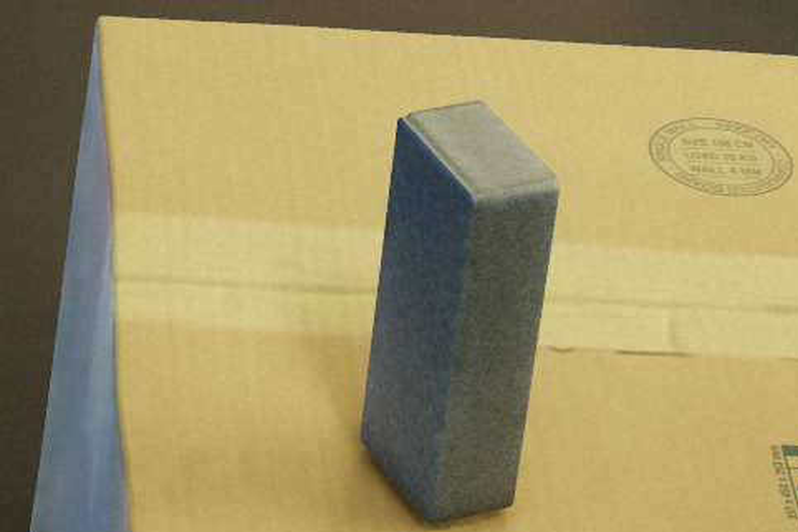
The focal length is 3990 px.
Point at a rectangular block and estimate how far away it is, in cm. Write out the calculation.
Pixel: (423, 373)
Edge pixels: (434, 522), (484, 102)
Apparent size = √((484 - 434)² + (522 - 102)²) = 423 px
Actual size ≈ 13.4 cm
Depth = focal length · actual size / apparent size = 3990 · 13.4 / 423 = 126.4 cm
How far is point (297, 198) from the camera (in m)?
1.402
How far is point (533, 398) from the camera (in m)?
1.325
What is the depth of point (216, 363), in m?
1.312
